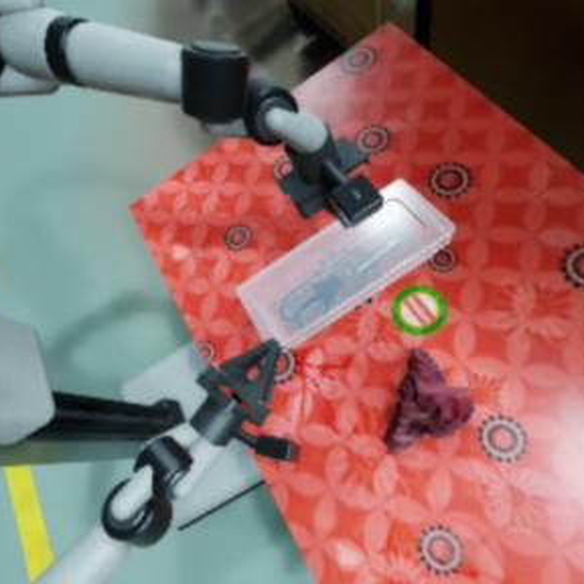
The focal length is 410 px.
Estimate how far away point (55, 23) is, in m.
0.405
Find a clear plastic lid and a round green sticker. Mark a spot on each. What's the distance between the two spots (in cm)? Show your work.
Clear plastic lid: pixel (404, 211), depth ≈ 56.5 cm
Round green sticker: pixel (420, 305), depth ≈ 59.3 cm
Gap in the image plane ≈ 13.2 cm
Depth gap = 59.3 - 56.5 = 2.8 cm
Distance = √(gap in the image plane² + depth gap²) = √(13.2² + 2.8²) = 13.5 cm
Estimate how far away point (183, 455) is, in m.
0.471
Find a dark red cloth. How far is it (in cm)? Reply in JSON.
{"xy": [424, 390], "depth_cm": 50.5}
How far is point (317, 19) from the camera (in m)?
1.649
